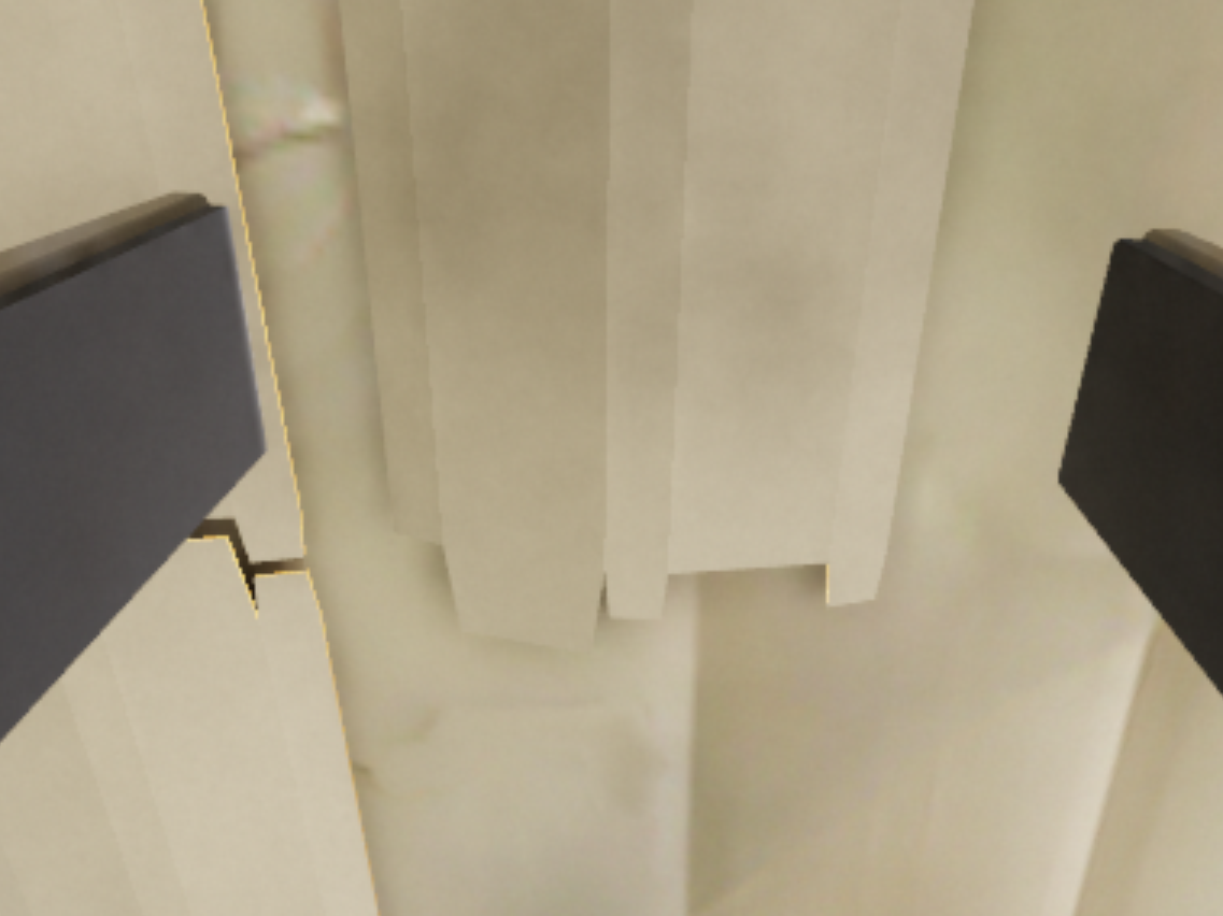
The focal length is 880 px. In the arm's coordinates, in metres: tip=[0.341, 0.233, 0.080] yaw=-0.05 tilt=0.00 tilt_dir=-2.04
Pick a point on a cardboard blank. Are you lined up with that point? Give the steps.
Cardboard blank: pixel (553, 272)
Spot straight below the gripper: (671, 273)
Gap right in the picture ~ -0.016 m
Gap up in the picture ~ -0.002 m
Picture right, in the arm's axes = (cos(yaw), sin(yaw)) = (cos(-0.05), sin(-0.05)) = (0.999, -0.050)
Picture up, in the arm's axes = (-sin(yaw), cos(yaw)) = (0.050, 0.999)
Move = gap right * picture right + gap up * picture up = -0.016 * (0.999, -0.050) + (-0.002) * (0.050, 0.999) = (-0.016, -0.001) m
New position = tip + move = (0.341, 0.233) + (-0.016, -0.001) = (0.325, 0.232) m
Distance to move = sqrt((-0.016)**2 + (-0.001)**2) = 0.016 m
Lined up (within 0.02 m)? 0.016 < 0.02, so yes
